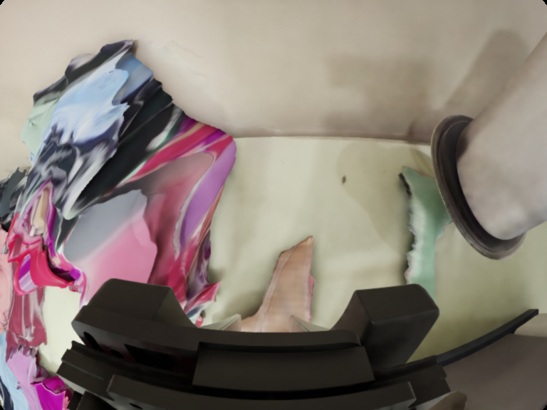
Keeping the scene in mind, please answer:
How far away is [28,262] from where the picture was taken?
4.58 inches

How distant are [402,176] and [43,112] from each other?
0.370m

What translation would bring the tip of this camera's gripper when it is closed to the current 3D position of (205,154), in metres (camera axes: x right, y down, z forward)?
(-0.056, -0.125, 0.057)

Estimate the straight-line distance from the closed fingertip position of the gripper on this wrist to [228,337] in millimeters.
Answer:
125

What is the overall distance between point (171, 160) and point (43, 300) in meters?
0.284

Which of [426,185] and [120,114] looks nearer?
[120,114]

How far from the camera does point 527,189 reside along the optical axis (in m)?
0.078

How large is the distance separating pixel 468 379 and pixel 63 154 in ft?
1.189

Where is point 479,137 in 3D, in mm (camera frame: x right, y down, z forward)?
(141, -46, 111)

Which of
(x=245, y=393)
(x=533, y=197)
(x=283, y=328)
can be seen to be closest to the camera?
(x=245, y=393)

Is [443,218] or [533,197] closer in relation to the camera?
[533,197]

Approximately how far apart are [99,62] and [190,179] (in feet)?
0.415

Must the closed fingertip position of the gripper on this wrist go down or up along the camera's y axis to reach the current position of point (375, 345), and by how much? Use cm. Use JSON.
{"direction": "up", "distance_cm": 4.7}

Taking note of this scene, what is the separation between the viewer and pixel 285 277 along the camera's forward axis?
0.617 ft

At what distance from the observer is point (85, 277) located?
0.362 feet

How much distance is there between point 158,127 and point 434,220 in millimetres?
268

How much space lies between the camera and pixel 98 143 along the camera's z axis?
117mm

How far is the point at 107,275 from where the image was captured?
10.3cm

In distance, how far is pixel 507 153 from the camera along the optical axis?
8.6 centimetres

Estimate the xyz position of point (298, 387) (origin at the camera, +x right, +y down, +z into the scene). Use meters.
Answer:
(0.004, 0.028, 0.028)

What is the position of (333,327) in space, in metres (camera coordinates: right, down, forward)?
(0.018, 0.036, 0.060)

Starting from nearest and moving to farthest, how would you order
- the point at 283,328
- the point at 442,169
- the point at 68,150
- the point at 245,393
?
the point at 245,393
the point at 68,150
the point at 442,169
the point at 283,328

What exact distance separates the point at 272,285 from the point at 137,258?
4.33 inches

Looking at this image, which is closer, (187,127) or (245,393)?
(245,393)

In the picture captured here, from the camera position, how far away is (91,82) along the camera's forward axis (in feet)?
0.359

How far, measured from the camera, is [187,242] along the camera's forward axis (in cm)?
16.1

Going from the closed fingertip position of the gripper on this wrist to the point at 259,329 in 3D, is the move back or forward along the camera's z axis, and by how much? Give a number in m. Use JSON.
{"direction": "forward", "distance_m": 0.025}
